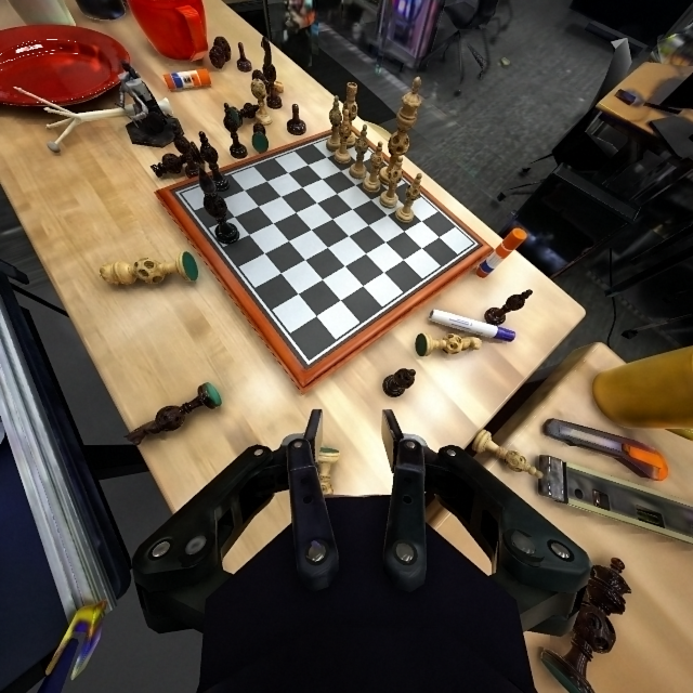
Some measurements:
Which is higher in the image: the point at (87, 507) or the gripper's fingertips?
the gripper's fingertips
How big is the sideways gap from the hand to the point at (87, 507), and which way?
32.5 centimeters left
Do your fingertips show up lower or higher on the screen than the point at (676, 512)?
higher
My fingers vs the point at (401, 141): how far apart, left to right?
7.6 centimeters right
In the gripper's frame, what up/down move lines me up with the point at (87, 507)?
17.5 centimeters down
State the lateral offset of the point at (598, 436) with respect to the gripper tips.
30.4 centimeters right
